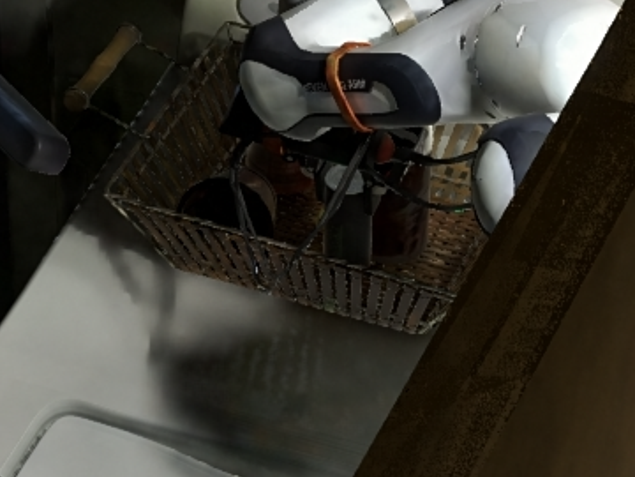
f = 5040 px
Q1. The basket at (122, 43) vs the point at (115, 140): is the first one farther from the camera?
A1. No

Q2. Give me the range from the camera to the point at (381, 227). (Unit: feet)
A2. Roughly 14.1 feet

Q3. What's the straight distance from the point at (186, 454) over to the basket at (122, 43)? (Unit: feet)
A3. Roughly 1.3 feet

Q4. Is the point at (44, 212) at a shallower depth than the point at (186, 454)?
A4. No

